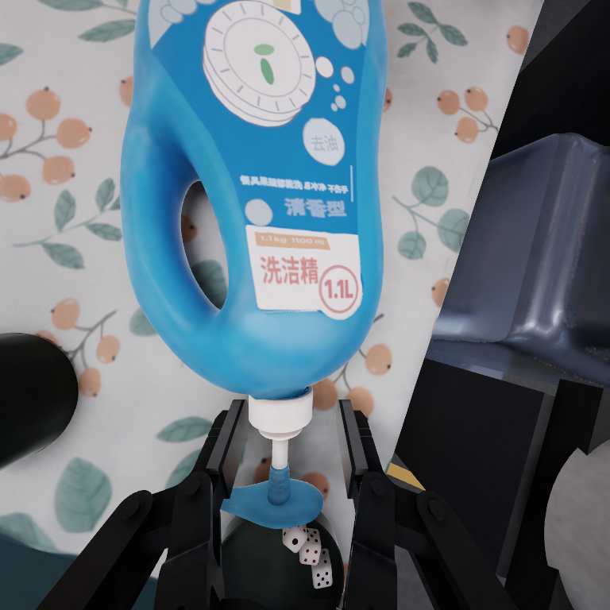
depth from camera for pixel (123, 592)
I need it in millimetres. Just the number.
70

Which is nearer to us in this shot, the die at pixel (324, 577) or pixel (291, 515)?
pixel (291, 515)

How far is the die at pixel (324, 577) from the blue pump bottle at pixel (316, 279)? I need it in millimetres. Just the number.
181

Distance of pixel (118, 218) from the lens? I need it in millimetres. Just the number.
147

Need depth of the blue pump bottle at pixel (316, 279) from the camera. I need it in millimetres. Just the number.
89

